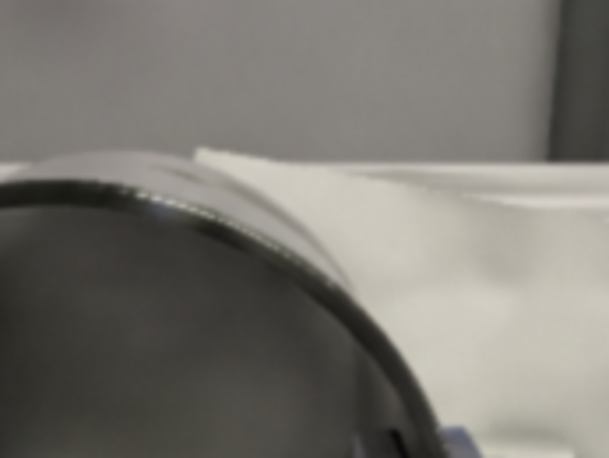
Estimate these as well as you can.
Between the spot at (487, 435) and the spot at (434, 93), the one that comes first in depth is the spot at (487, 435).
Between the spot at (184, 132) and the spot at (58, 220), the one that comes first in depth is the spot at (58, 220).
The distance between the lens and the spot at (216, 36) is 0.45 m.
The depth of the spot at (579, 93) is 0.46 m.
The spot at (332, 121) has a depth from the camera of 0.47 m.
